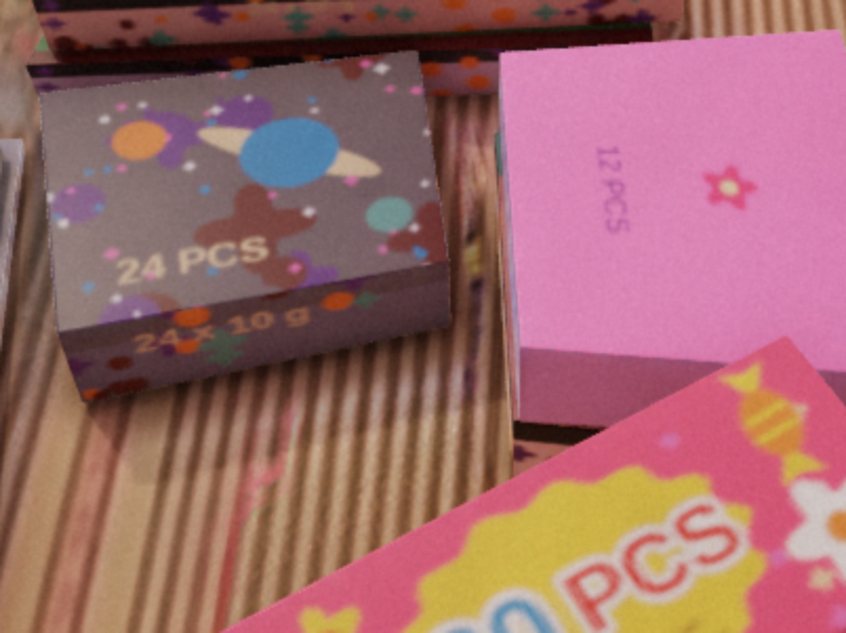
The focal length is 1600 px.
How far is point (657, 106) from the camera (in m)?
0.572
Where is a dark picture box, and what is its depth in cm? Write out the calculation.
Position in the image: (192, 194)
Edge pixels: (50, 249), (439, 201)
Span in the image = √((439 - 50)² + (249 - 201)²) = 392 px
Real span ≈ 14.3 cm
Depth = focal length × real span / span in the image = 1600 × 14.3 / 392 = 58.4 cm
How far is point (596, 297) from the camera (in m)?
0.515
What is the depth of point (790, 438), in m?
0.423
